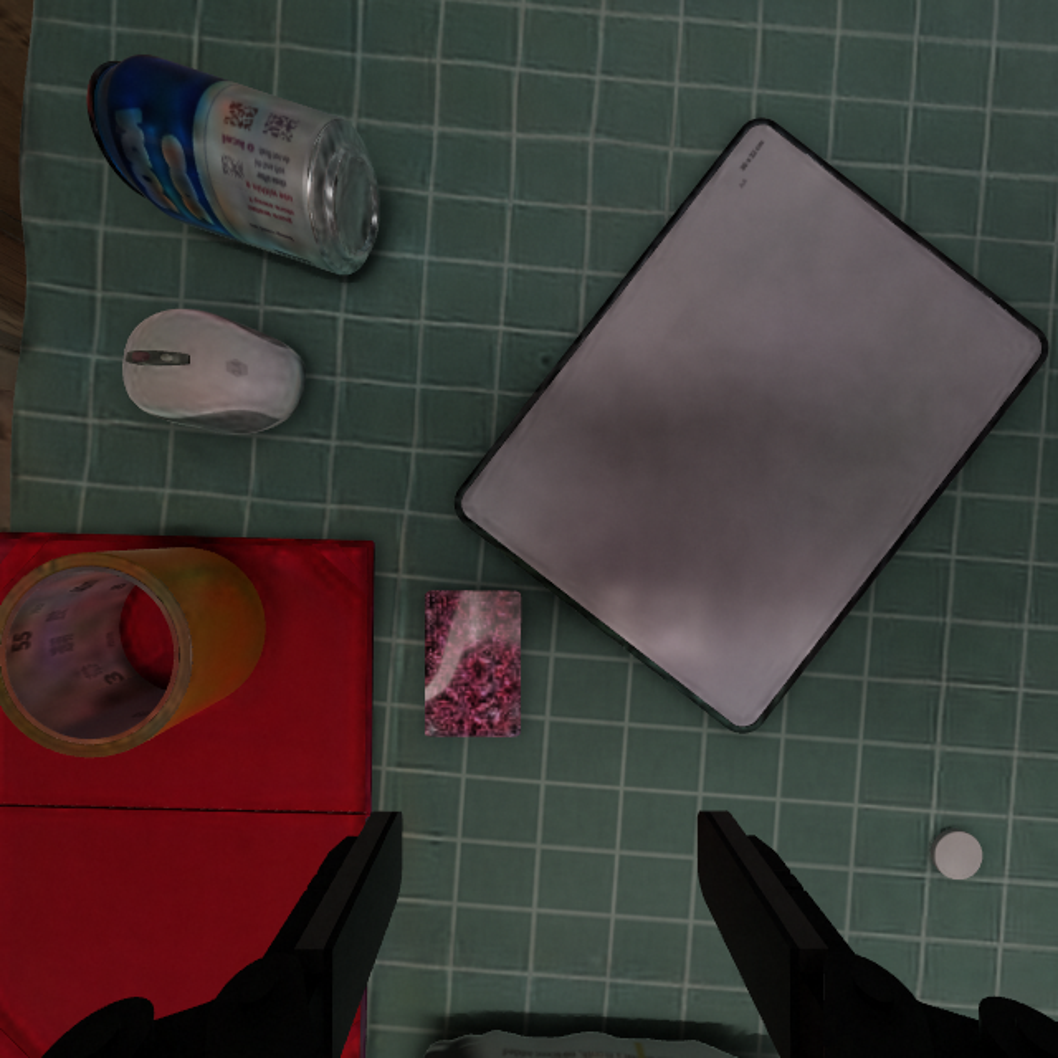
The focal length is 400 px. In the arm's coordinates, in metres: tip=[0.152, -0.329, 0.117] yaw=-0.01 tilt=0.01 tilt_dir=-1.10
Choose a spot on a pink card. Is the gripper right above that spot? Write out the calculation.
Pink card: at (465, 667)
Where the gripper would land: (537, 666)
Error right in the image ≈ -0.043 m
Error up in the image ≈ 0.001 m
Image right, in the arm's axes = (cos(yaw), sin(yaw)) = (cos(-0.01), sin(-0.01)) = (1.000, -0.010)
Image up, in the arm's axes = (-sin(yaw), cos(yaw)) = (0.010, 1.000)
Move = error right × image right + error up × image up = -0.043 × (1.000, -0.010) + 0.001 × (0.010, 1.000) = (-0.043, 0.001) m
New position = tip + move = (0.152, -0.329) + (-0.043, 0.001) = (0.109, -0.328) m
Distance to move = √((-0.043)² + 0.001²) = 0.043 m
Lined up (within 0.02 m)? 0.043 ≥ 0.02, so no
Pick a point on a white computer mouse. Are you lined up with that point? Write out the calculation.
White computer mouse: at (242, 364)
Where the gripper would land: (537, 666)
Error right in the image ≈ -0.155 m
Error up in the image ≈ 0.170 m
Image right, in the arm's axes = (cos(yaw), sin(yaw)) = (cos(-0.01), sin(-0.01)) = (1.000, -0.010)
Image up, in the arm's axes = (-sin(yaw), cos(yaw)) = (0.010, 1.000)
Move = error right × image right + error up × image up = -0.155 × (1.000, -0.010) + 0.170 × (0.010, 1.000) = (-0.153, 0.172) m
New position = tip + move = (0.152, -0.329) + (-0.153, 0.172) = (-0.001, -0.157) m
Distance to move = √((-0.153)² + 0.172²) = 0.230 m
Lined up (within 0.02 m)? 0.230 ≥ 0.02, so no
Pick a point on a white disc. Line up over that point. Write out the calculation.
White disc: at (959, 852)
Where the gripper would land: (537, 666)
Error right in the image ≈ 0.251 m
Error up in the image ≈ -0.111 m
Image right, in the arm's axes = (cos(yaw), sin(yaw)) = (cos(-0.01), sin(-0.01)) = (1.000, -0.010)
Image up, in the arm's axes = (-sin(yaw), cos(yaw)) = (0.010, 1.000)
Move = error right × image right + error up × image up = 0.251 × (1.000, -0.010) + (-0.111) × (0.010, 1.000) = (0.250, -0.114) m
New position = tip + move = (0.152, -0.329) + (0.250, -0.114) = (0.402, -0.443) m
Distance to move = √(0.250² + (-0.114)²) = 0.275 m
Lined up before moving (within 0.02 m)? 0.275 ≥ 0.02, so no
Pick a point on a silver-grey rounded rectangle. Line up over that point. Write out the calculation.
Silver-grey rounded rectangle: at (822, 400)
Where the gripper would land: (537, 666)
Error right in the image ≈ 0.169 m
Error up in the image ≈ 0.159 m
Image right, in the arm's axes = (cos(yaw), sin(yaw)) = (cos(-0.01), sin(-0.01)) = (1.000, -0.010)
Image up, in the arm's axes = (-sin(yaw), cos(yaw)) = (0.010, 1.000)
Move = error right × image right + error up × image up = 0.169 × (1.000, -0.010) + 0.159 × (0.010, 1.000) = (0.171, 0.157) m
New position = tip + move = (0.152, -0.329) + (0.171, 0.157) = (0.323, -0.172) m
Distance to move = √(0.171² + 0.157²) = 0.232 m
Lined up before moving (within 0.02 m)? 0.232 ≥ 0.02, so no
